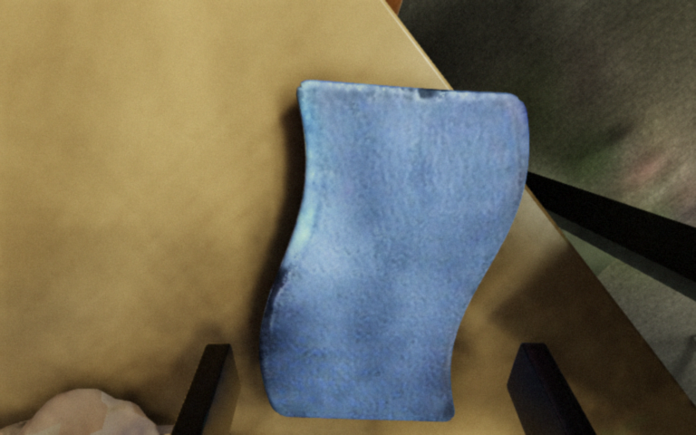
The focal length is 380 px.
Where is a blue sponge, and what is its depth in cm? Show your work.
Pixel: (348, 328)
Endpoints: (368, 419), (418, 88)
Apparent size = √((418 − 368)² + (419 − 88)²) = 335 px
True size ≈ 10.4 cm
Depth = focal length × true size / apparent size = 380 × 10.4 / 335 = 11.8 cm
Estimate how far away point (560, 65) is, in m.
0.817
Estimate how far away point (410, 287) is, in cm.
11.3
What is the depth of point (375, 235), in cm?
10.8
